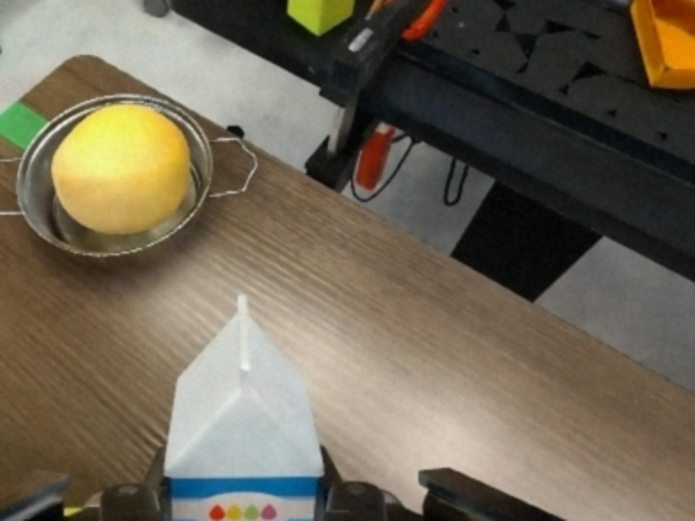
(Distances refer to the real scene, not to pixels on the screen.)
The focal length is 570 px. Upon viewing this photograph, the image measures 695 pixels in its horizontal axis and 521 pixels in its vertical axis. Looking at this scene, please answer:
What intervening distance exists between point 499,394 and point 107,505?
0.206m

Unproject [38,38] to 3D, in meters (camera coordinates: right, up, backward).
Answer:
(-0.747, 0.539, -1.228)

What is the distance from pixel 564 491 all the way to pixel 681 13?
0.875ft

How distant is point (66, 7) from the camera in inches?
50.40

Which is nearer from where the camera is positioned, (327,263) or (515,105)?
(327,263)

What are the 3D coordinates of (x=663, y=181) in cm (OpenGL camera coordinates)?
(15.5, 4.3, -32.5)

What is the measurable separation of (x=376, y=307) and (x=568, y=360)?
8.9 centimetres

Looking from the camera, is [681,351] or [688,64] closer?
[688,64]

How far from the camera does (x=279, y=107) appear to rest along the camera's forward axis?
1.226 meters

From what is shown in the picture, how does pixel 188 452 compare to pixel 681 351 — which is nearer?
pixel 188 452

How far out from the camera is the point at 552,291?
112.3 centimetres

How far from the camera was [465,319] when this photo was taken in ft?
0.980

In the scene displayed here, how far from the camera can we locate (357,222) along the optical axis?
0.314m

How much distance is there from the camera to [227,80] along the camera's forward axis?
4.073 feet

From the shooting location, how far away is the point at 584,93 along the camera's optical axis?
33.0 centimetres

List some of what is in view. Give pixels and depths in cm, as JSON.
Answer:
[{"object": "orange wedge tray", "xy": [692, 45], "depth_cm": 35.3}, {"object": "round fruit", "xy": [149, 179], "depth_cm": 24.6}]

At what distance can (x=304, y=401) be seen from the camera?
165mm

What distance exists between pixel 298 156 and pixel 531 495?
977mm
